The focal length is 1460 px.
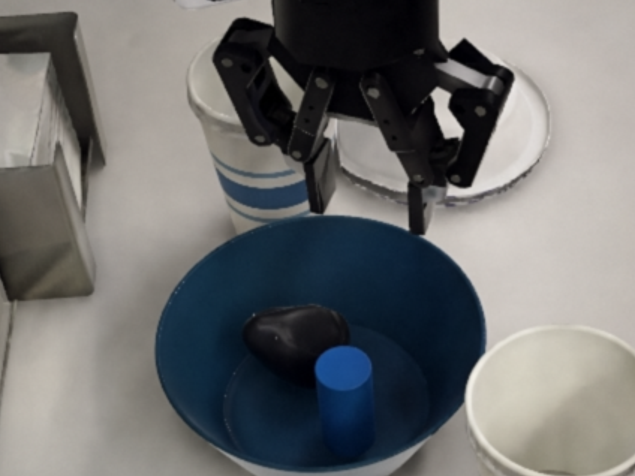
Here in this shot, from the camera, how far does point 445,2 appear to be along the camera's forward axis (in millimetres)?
1067

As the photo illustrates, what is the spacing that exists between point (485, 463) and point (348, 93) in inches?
7.02

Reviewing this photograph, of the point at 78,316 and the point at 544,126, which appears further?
the point at 544,126

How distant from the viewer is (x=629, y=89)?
98.9 centimetres

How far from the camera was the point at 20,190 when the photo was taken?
824 millimetres

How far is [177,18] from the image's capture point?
3.522ft

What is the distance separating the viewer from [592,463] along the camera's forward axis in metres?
0.737

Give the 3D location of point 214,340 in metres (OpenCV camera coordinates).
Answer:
(-0.058, 0.058, 0.825)

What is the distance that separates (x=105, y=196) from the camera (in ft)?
3.118

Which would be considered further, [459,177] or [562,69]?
[562,69]

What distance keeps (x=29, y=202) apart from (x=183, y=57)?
248 mm

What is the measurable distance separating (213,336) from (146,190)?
163mm

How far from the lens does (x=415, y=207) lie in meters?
0.704

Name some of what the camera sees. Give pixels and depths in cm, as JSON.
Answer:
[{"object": "metal napkin holder", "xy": [42, 207], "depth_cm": 83.4}, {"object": "blue cylinder", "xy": [348, 385], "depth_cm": 75.1}, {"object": "paper cup", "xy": [553, 383], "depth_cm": 71.3}]

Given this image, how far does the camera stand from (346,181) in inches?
37.23

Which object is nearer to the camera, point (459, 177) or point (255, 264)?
point (459, 177)

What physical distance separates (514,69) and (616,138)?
90mm

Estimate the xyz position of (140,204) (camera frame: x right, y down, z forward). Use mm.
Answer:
(-115, -22, 944)
